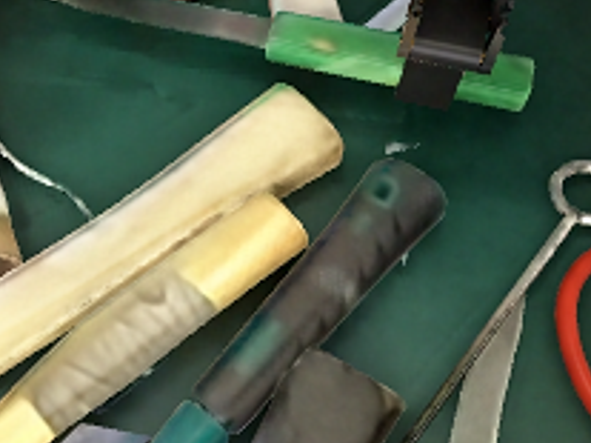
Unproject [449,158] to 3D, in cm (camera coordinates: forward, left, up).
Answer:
(40.0, -7.0, 3.0)

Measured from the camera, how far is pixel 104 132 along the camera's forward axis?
0.391 meters

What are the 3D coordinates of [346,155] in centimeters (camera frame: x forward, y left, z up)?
(39.6, -2.3, 3.1)

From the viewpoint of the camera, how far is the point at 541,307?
0.368m

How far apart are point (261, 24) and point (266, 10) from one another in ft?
0.162

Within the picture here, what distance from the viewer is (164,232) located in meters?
0.339

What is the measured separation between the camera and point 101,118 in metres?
0.395

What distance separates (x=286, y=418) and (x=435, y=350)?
7.7cm

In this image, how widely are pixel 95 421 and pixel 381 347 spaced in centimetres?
12.1

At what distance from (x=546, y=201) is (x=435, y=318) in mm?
80

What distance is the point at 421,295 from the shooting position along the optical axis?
366 mm

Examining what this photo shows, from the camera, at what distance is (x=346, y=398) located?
1.037 ft

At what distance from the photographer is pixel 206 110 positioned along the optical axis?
0.402m

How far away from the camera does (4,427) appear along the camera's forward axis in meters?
0.291
